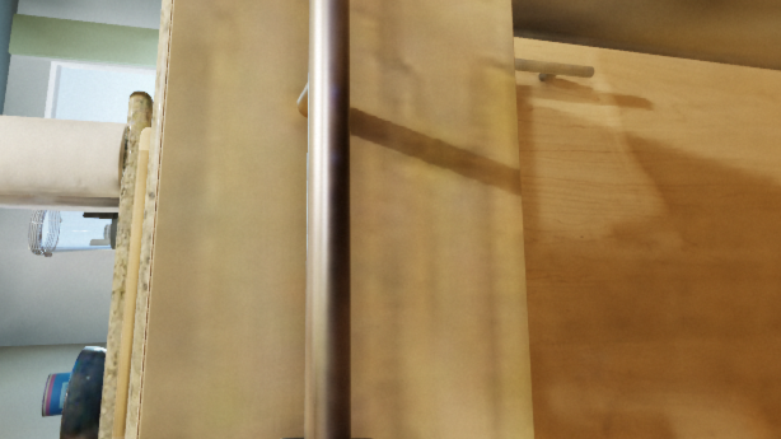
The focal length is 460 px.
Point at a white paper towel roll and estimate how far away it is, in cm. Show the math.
Pixel: (52, 166)
Opposite edges: (20, 208), (26, 117)
Span in pixels = sqrt((26 - 20)**2 + (208 - 117)**2) = 91 px
Physical span ~ 16.3 cm
Distance from the camera = focal length * physical span / span in pixels = 460 * 16.3 / 91 = 82.4 cm
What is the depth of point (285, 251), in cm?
13.4
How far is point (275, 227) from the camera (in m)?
0.135
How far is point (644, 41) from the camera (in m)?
0.544
